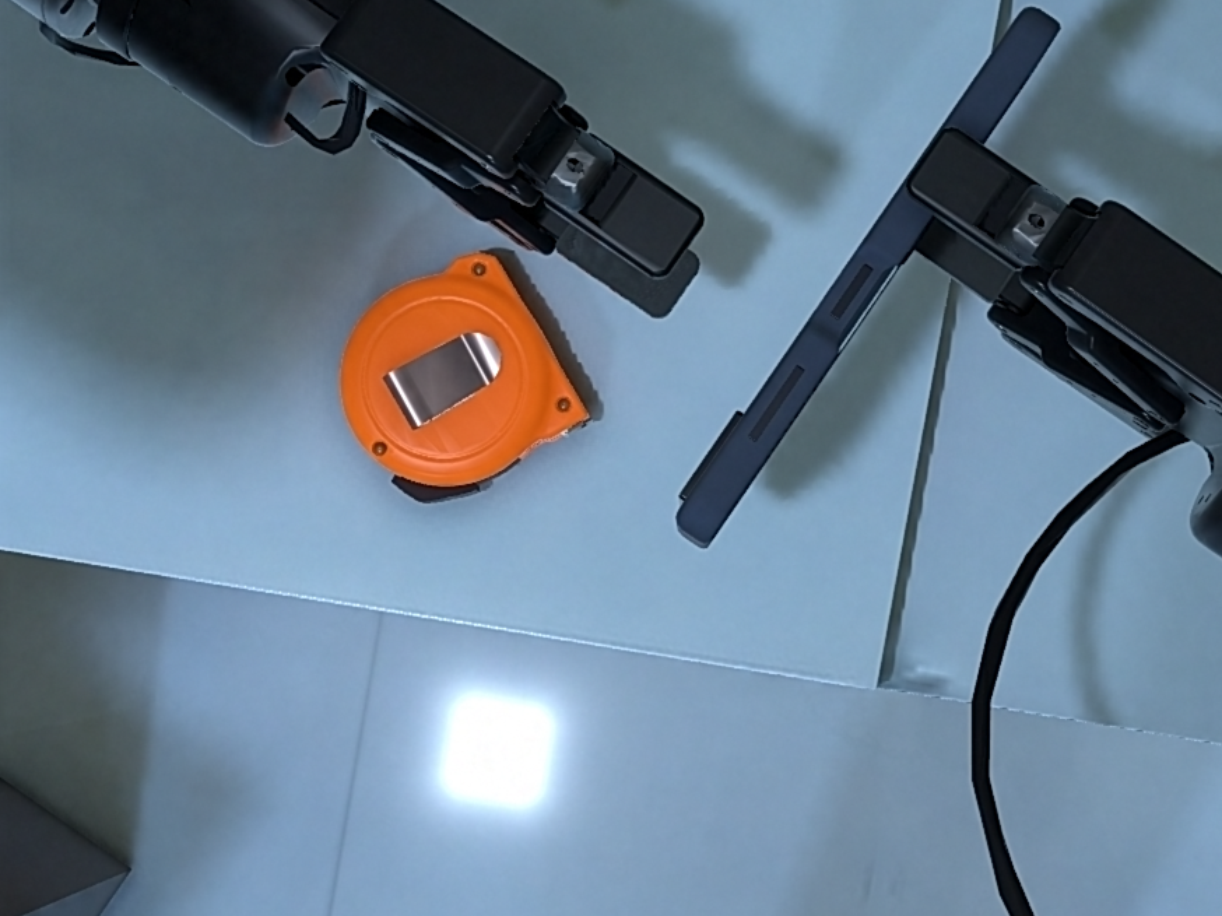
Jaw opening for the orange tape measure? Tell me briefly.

Measured across, the orange tape measure comes to 2.6 in.

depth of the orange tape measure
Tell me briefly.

In camera coordinates, the orange tape measure has a depth of 36.9 in.

